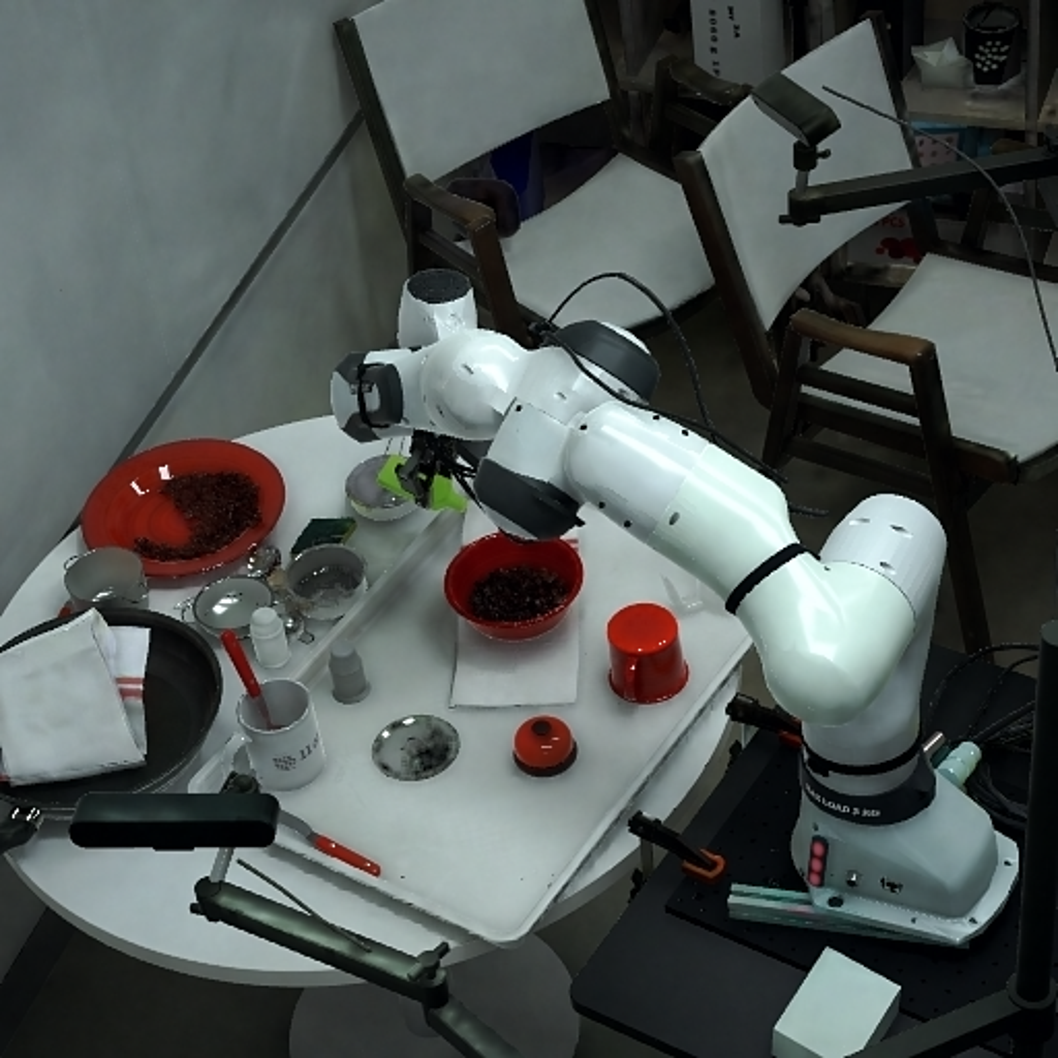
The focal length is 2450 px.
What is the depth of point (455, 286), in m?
2.679
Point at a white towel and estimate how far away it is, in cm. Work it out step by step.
Pixel: (54, 689)
Edges: (74, 620), (74, 779)
Apparent span = 779 - 620 = 159 px
Real span ≈ 18.1 cm
Depth = focal length · real span / apparent span = 2450 · 18.1 / 159 = 278.9 cm
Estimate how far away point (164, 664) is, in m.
2.879
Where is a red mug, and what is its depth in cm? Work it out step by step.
Pixel: (645, 670)
Edges: (648, 603), (648, 704)
Apparent span = 704 - 603 = 101 px
Real span ≈ 11.4 cm
Depth = focal length · real span / apparent span = 2450 · 11.4 / 101 = 276.5 cm
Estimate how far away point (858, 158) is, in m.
3.750
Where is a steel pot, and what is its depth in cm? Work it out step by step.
Pixel: (321, 594)
Edges: (295, 609), (355, 549)
Apparent span = √((355 - 295)² + (609 - 549)²) = 85 px
Real span ≈ 10.3 cm
Depth = focal length · real span / apparent span = 2450 · 10.3 / 85 = 296.9 cm
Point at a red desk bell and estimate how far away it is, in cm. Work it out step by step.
Pixel: (538, 738)
Edges: (545, 714), (545, 776)
Apparent span = 776 - 714 = 62 px
Real span ≈ 6.8 cm
Depth = focal length · real span / apparent span = 2450 · 6.8 / 62 = 268.7 cm
